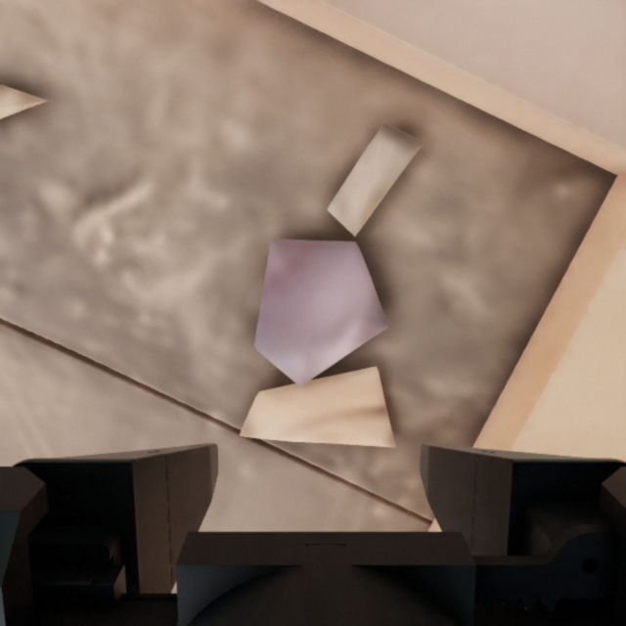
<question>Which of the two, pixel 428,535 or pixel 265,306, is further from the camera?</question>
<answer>pixel 265,306</answer>
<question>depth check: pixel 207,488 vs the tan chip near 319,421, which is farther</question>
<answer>the tan chip near 319,421</answer>
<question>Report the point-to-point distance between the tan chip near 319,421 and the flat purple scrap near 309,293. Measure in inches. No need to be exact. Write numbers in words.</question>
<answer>two inches</answer>
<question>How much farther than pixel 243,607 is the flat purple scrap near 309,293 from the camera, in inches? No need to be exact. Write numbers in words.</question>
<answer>five inches</answer>
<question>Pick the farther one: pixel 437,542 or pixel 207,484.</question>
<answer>pixel 207,484</answer>
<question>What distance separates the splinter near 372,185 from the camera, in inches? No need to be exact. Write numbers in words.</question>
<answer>eight inches</answer>
